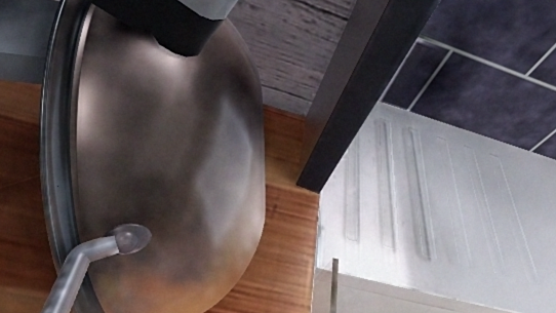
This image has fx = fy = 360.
How far into the scene is the round metal container @ column 144, row 210, counting from the camera?

62 millimeters

depth of pixel column 23, row 114

159 millimeters

how far between pixel column 207, row 168 and the round metal container @ column 144, row 210

12 millimeters

